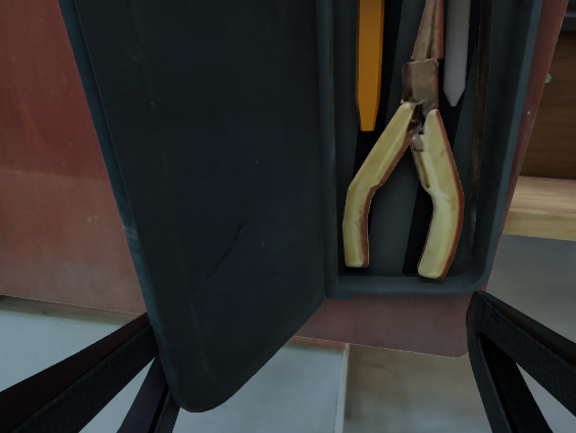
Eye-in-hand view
I want to know how far the thin brown file at (x=482, y=49) is from the camera. Use millimeters.
112 mm
Is it the case that the spot at pixel (x=242, y=266) is closer to the camera than the yellow handled pliers at (x=438, y=181)? True or false?
True
Which is the more distant of the utility knife at (x=365, y=51) and the spot at pixel (x=17, y=291)?
The spot at pixel (x=17, y=291)
Estimate the camera's range to the slim grey pointed strip at (x=459, y=47). Use millimeters.
114 mm
Is the spot at pixel (x=322, y=219) nearer the camera than the spot at pixel (x=162, y=111), or is it the reverse?
The spot at pixel (x=162, y=111)
Is the spot at pixel (x=5, y=146) at a shallower depth than the spot at pixel (x=142, y=354)? True or false?
False
Let me know the depth of the spot at pixel (x=173, y=215). Use millimeters.
78 mm
Judging from the image, how far is the slim grey pointed strip at (x=459, y=47) from the thin brown file at (x=482, y=49) in millimeters?
9 mm
